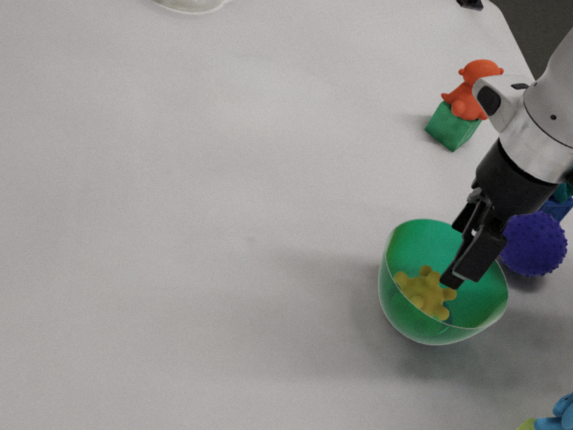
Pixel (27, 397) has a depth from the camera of 816 millimetres.
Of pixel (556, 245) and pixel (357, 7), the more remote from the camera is pixel (357, 7).
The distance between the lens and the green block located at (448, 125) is 1255 millimetres.
